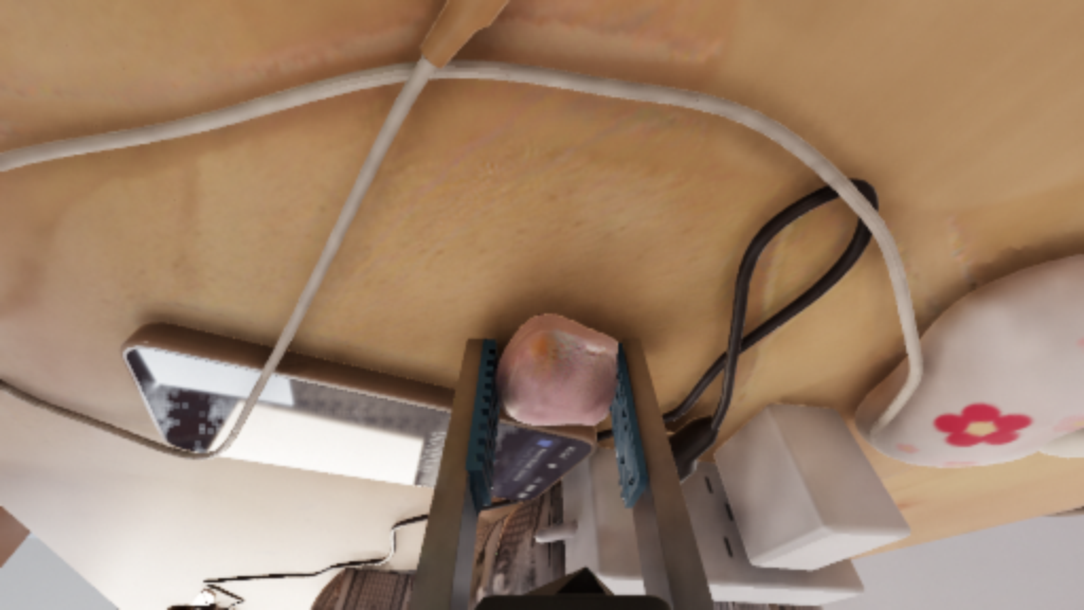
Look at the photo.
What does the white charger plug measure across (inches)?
To fit around the white charger plug, the fingers should spread 2.1 inches.
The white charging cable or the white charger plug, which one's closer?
The white charger plug and the white charging cable differ in depth, and the closer of them is the white charging cable.
